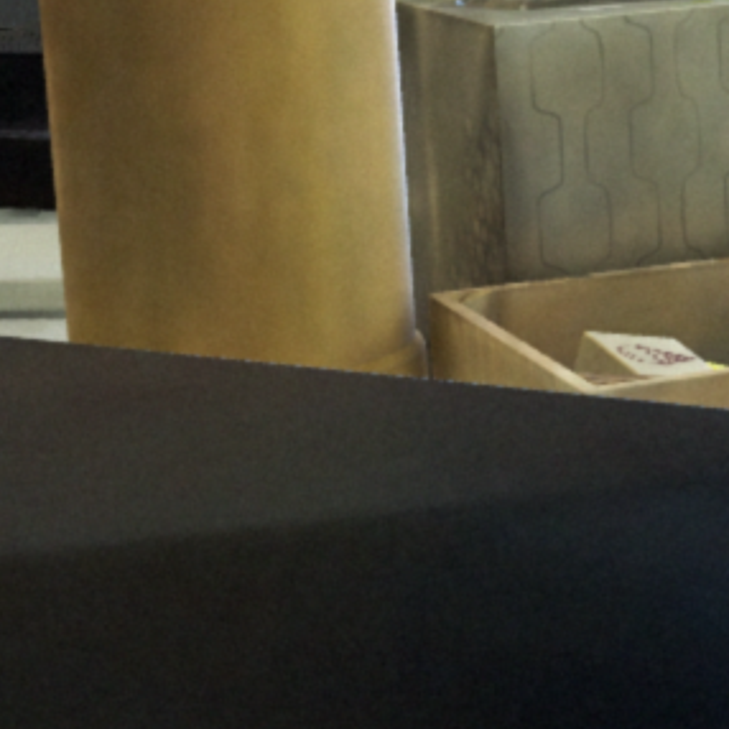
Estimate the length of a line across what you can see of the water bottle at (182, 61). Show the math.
Physical size ≈ 8.8 cm
Endpoints: (46, 73), (397, 44)
Size in the image = √((397 - 46)² + (73 - 44)²) = 352 px
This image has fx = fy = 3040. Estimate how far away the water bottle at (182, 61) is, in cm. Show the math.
Depth = focal length · physical size / size in the image = 3040 · 8.8 / 352 = 76.0 cm
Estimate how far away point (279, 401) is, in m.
0.326
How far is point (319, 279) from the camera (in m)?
0.759
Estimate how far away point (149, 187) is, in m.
0.749
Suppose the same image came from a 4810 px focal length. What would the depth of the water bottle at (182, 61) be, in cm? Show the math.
Depth = focal length · physical size / size in the image = 4810 · 8.8 / 352 = 120.2 cm
